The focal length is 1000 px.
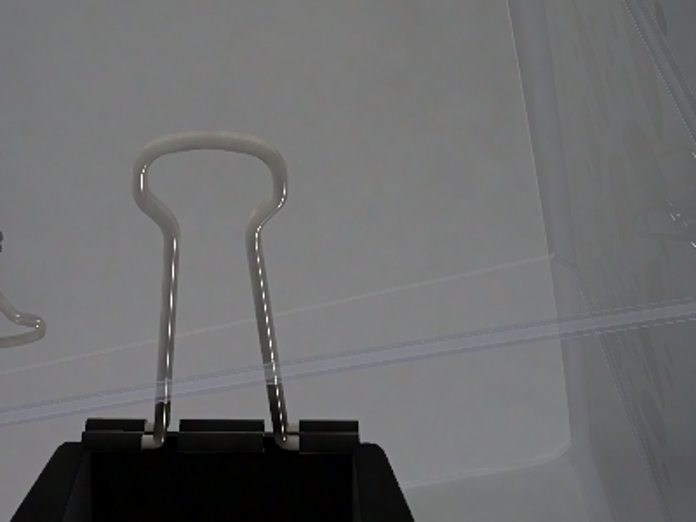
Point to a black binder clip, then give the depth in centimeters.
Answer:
(256, 482), 11.8 centimeters

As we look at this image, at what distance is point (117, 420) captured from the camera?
117 millimetres

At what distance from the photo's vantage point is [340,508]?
0.119 m

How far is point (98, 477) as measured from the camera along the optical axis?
118mm

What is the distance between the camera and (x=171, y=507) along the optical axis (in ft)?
0.389

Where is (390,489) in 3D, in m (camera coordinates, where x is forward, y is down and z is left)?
(0.109, 0.025, -0.004)

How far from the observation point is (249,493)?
119 mm

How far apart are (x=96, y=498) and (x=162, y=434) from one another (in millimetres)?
12

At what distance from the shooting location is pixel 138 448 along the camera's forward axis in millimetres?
115

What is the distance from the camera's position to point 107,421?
0.384 ft

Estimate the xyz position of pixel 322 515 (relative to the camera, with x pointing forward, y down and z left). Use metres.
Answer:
(0.119, 0.030, 0.003)

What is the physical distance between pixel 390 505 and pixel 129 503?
33 mm

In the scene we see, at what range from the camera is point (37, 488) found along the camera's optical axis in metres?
0.107
